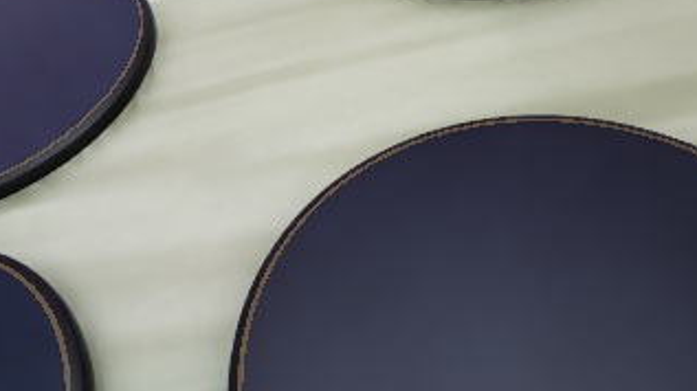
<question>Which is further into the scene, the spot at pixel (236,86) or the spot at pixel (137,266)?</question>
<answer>the spot at pixel (236,86)</answer>
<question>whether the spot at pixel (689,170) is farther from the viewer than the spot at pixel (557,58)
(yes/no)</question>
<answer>no</answer>
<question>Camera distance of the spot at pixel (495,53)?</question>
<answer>roughly 151 millimeters</answer>
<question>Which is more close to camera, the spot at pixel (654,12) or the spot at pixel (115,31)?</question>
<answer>the spot at pixel (654,12)</answer>
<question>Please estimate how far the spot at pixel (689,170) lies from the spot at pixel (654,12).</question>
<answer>roughly 59 millimeters</answer>
